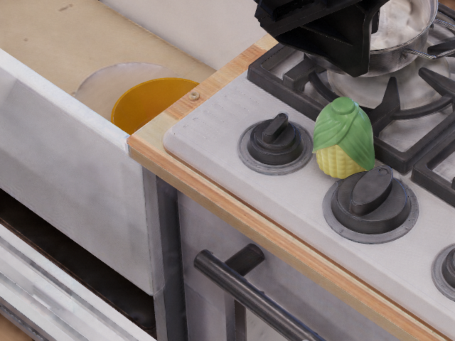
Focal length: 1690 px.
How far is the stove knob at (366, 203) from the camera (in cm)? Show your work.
Physical size: about 4.7 cm
Opposite edges: (334, 215), (405, 191)
Size in pixels = sqrt((405 - 334)^2 + (215 - 191)^2) = 75 px
Distance = focal length * physical size / size in pixels = 1690 * 4.7 / 75 = 105.9 cm
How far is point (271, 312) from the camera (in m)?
1.077
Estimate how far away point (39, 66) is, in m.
1.297
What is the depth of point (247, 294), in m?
1.091
